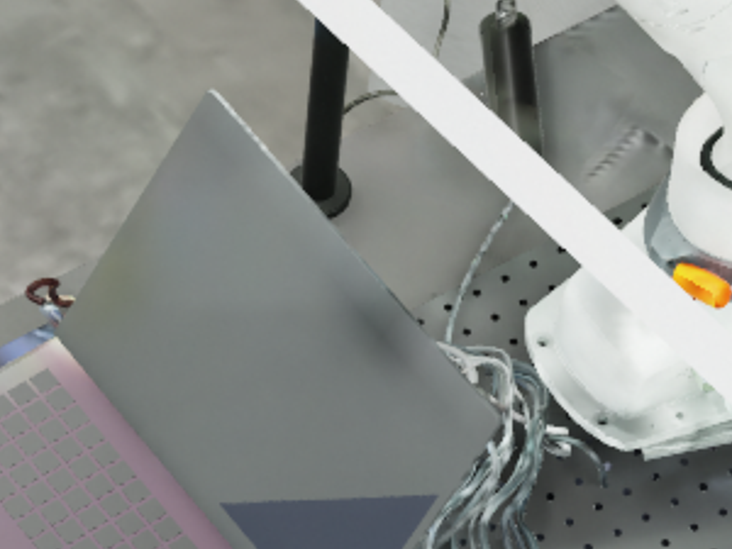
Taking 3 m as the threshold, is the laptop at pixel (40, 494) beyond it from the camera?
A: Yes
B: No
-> A
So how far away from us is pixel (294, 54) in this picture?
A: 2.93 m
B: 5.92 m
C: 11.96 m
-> B
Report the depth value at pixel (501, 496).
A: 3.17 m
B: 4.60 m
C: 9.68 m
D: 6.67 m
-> B
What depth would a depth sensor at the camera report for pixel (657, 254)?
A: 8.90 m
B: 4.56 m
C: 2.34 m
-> B
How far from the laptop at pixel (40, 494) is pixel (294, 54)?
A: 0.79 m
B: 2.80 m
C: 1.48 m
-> C
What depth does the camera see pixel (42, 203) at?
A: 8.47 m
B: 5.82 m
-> B
